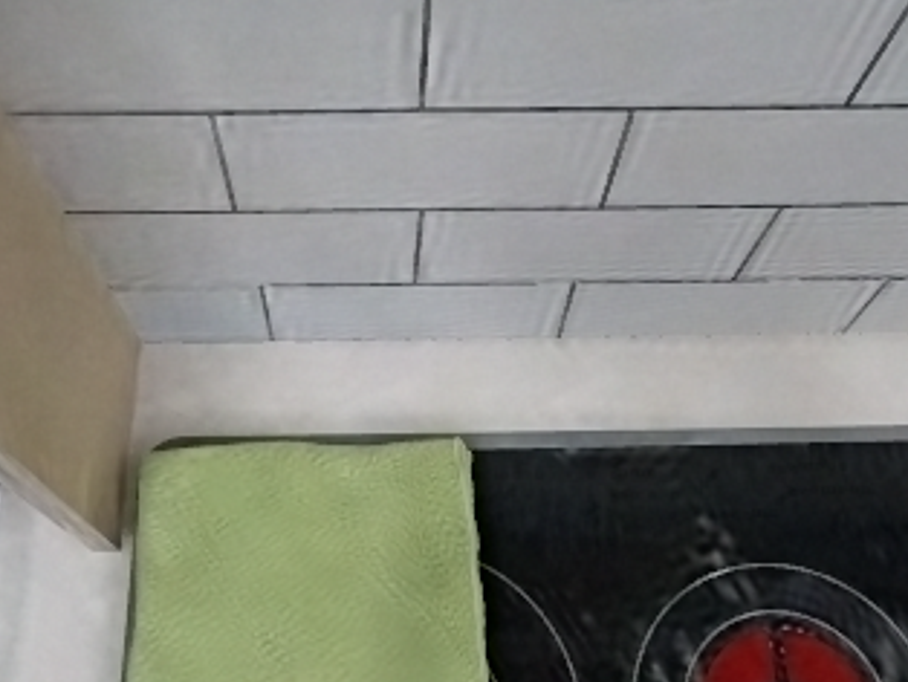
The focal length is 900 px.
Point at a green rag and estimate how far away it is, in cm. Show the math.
Pixel: (299, 553)
Endpoints: (135, 619), (485, 619)
Span in the image = 485 − 135 = 350 px
Real span ≈ 10.2 cm
Distance = focal length × real span / span in the image = 900 × 10.2 / 350 = 26.2 cm
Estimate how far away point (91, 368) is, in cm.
26.0
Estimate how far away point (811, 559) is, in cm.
28.1
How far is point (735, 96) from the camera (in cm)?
20.6
